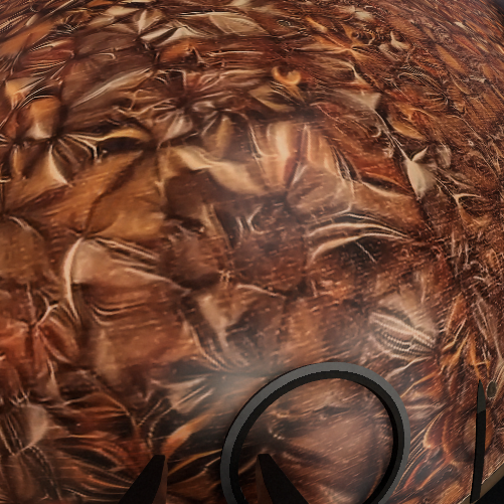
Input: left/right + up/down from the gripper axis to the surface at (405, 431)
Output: It's 9.1 centimetres to the right and 1.1 centimetres down in the gripper's frame.
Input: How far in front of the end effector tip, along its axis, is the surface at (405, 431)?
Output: 1.1 centimetres in the pointing direction.
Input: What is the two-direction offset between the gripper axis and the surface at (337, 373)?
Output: The in-plane displacement from the gripper axis to the surface at (337, 373) amounts to 5.5 centimetres to the right and 1.7 centimetres up.
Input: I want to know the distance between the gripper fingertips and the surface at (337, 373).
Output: Roughly 6.5 centimetres.
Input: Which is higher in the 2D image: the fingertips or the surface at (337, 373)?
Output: In the 2D image, the surface at (337, 373) appears higher than the fingertips.
